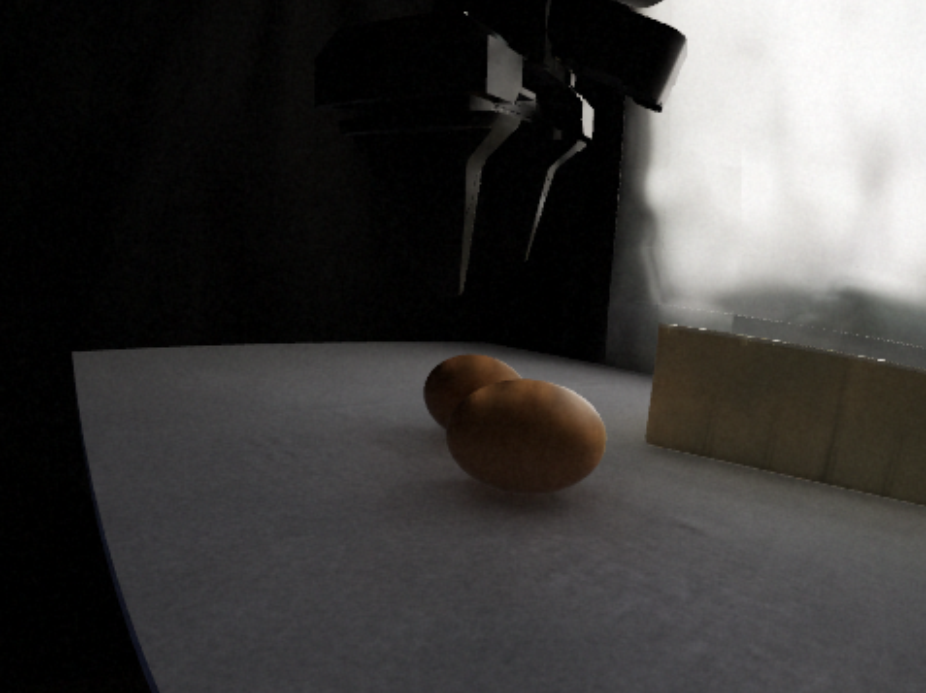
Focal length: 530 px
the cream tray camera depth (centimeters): 23.2
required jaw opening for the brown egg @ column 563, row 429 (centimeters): 5.7
